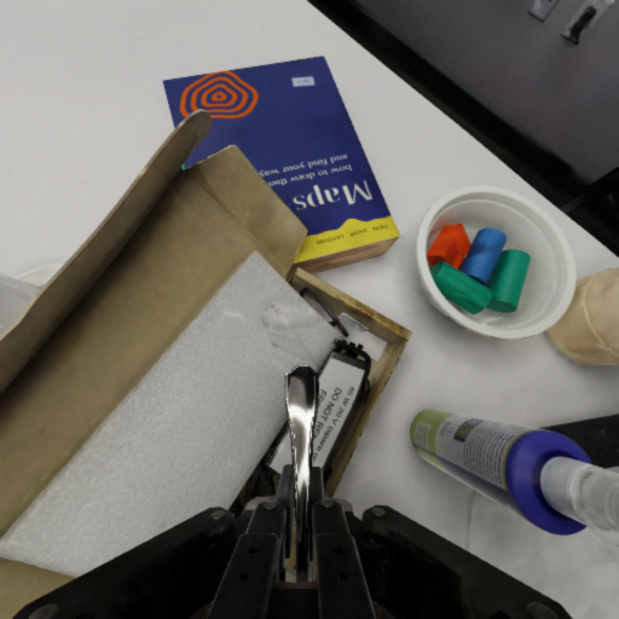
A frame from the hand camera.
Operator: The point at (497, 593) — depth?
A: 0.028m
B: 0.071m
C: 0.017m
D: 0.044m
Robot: B
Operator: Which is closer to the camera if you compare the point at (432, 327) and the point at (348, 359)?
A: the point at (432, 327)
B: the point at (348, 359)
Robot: B
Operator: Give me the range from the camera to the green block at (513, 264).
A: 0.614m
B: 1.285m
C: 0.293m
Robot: C
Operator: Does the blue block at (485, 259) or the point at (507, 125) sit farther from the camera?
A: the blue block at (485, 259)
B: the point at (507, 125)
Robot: B
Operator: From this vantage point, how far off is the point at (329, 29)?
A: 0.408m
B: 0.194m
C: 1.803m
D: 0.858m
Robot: A
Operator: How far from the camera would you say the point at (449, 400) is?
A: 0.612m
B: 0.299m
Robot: B
